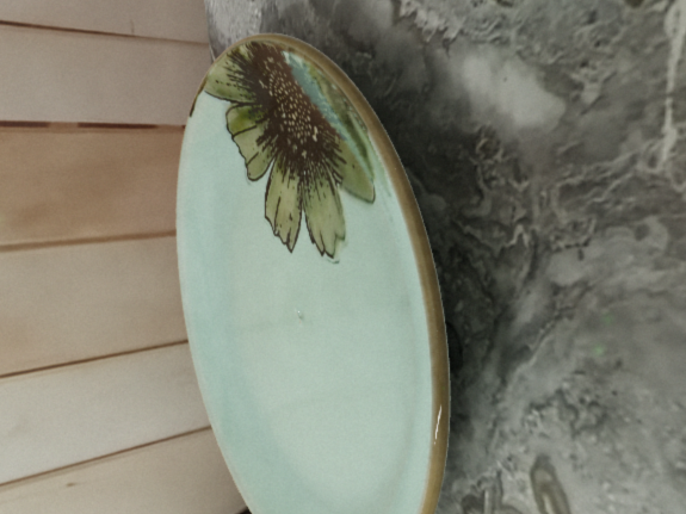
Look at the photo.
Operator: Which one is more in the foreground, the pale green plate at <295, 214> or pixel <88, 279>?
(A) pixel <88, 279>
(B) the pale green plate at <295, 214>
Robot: B
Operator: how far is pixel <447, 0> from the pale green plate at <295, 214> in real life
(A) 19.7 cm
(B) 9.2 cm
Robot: B
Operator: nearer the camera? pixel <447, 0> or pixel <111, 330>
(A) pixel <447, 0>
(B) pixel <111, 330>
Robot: A
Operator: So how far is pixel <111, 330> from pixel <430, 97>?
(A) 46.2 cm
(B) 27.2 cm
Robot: B
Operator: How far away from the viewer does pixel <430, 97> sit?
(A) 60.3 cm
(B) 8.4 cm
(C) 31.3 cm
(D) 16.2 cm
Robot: D
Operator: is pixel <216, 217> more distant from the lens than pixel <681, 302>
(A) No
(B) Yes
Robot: B
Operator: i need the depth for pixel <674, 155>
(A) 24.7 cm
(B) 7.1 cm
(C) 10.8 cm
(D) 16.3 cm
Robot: C
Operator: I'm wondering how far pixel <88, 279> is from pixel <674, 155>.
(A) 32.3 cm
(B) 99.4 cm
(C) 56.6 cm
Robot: A
